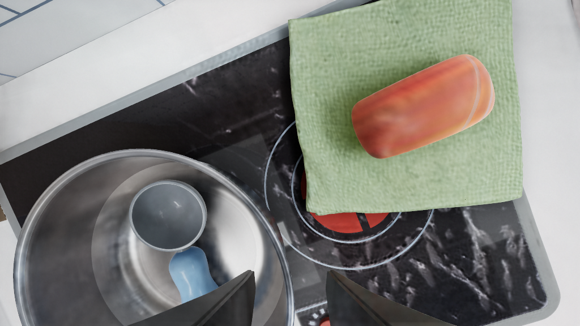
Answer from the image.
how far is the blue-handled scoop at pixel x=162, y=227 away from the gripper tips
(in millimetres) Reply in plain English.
Approximately 78 millimeters.

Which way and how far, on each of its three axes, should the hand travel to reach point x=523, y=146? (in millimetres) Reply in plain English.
Estimate: 121 millimeters to the right, 34 millimeters up and 54 millimeters forward.

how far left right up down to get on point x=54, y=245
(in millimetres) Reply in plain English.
About 109 millimeters to the left and 1 millimeter up.

